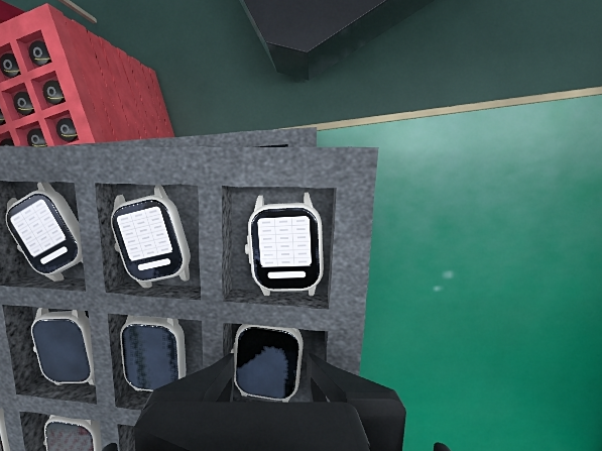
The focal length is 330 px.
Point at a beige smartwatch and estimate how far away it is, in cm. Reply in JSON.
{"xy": [49, 240], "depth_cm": 19.1}
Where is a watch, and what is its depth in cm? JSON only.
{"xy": [291, 228], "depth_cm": 16.9}
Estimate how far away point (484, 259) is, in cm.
22.3
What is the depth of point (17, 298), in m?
0.194
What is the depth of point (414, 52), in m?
0.857
